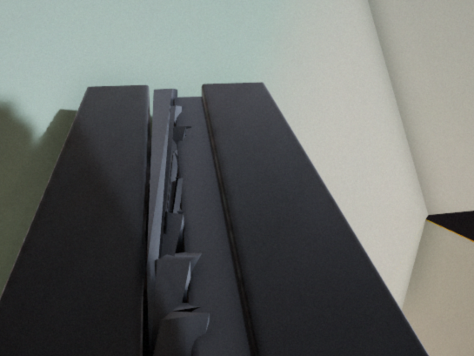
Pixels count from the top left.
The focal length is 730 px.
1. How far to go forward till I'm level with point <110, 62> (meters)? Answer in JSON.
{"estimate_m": 0.028}
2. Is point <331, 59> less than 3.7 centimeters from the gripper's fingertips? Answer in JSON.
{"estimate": false}
